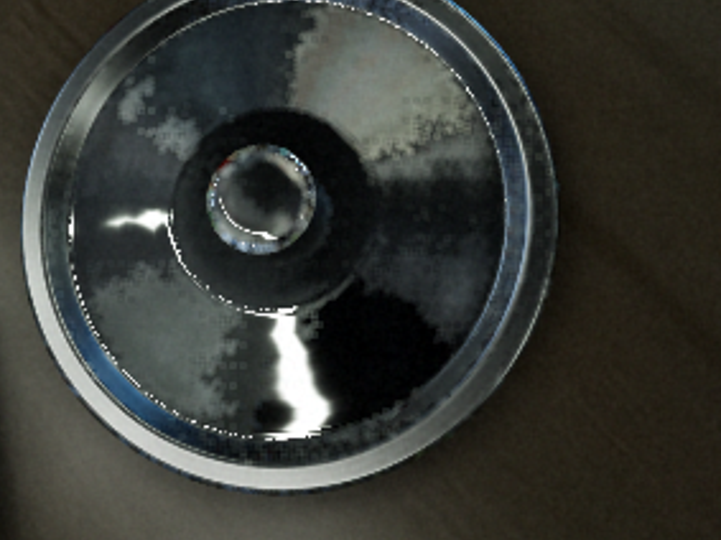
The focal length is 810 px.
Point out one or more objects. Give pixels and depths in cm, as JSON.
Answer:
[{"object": "silver pot lid", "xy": [273, 161], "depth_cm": 12.9}]

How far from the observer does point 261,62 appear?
143mm

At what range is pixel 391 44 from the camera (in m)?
0.14

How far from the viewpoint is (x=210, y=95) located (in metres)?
0.14

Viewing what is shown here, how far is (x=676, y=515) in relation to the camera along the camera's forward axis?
5.10 inches

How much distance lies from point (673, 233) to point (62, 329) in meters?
0.11

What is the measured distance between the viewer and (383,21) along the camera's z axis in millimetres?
143

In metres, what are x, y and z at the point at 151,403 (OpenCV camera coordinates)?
(-0.037, 0.024, 0.140)

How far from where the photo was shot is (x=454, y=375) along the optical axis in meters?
0.13

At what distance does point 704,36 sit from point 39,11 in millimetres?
133

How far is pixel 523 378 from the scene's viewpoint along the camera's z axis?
135mm

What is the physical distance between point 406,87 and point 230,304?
0.160ft

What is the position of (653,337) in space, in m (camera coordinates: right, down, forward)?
(0.051, 0.012, 0.133)

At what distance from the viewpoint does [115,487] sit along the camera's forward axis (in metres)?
0.14
